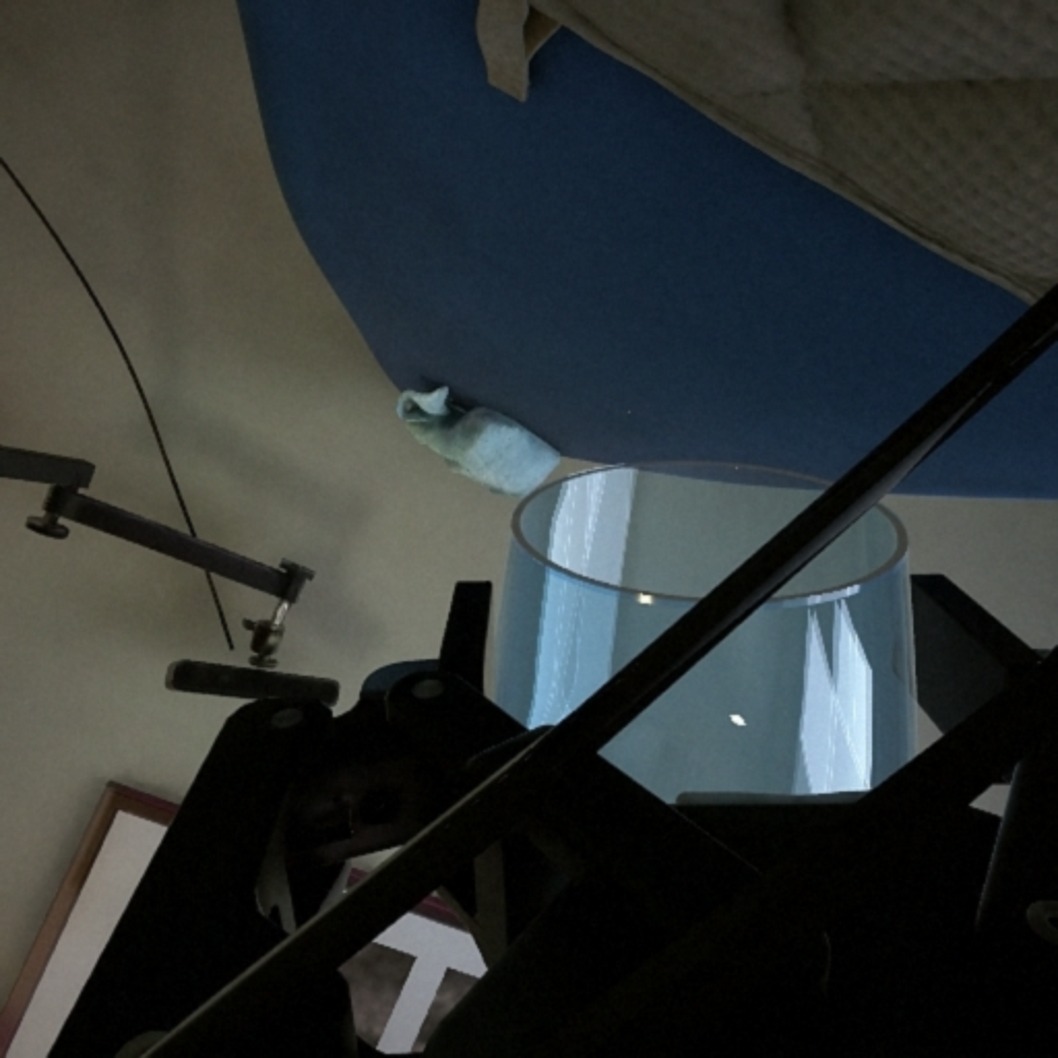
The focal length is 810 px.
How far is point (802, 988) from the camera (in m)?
0.064
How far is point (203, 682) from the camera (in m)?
0.787
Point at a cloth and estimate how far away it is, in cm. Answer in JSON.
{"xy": [445, 420], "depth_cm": 71.2}
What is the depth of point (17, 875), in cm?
89.7
